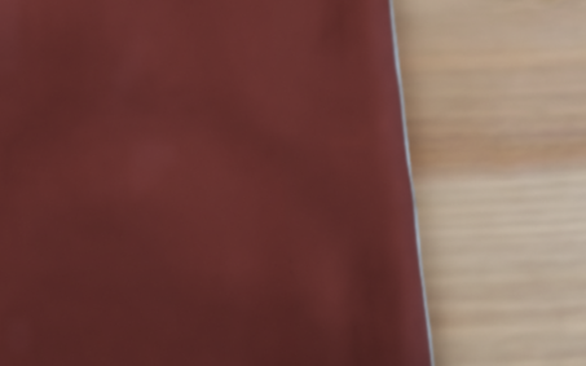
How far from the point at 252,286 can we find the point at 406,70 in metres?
0.053

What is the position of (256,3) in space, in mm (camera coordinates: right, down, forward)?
(-7, -35, 175)

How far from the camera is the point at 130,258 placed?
0.541 feet

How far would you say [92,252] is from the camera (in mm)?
164

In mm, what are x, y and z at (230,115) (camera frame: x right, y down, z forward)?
(-12, -13, 171)

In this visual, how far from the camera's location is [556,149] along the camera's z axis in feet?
0.590

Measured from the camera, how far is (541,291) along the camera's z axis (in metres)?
0.174

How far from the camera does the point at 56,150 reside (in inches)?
6.51

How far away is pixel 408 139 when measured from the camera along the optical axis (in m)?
0.177

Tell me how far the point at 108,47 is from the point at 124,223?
0.034 meters

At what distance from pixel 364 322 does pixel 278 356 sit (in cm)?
1.7

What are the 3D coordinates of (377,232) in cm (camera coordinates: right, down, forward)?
(1.6, 0.9, 16.9)

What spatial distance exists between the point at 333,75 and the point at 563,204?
51 millimetres

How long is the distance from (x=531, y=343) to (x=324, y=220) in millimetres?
46

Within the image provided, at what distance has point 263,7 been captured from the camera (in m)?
0.175

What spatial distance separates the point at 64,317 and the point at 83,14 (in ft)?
0.191

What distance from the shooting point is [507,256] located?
175mm

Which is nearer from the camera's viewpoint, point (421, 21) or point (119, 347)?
point (119, 347)

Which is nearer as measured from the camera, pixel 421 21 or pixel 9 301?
pixel 9 301

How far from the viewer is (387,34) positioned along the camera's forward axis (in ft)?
0.579
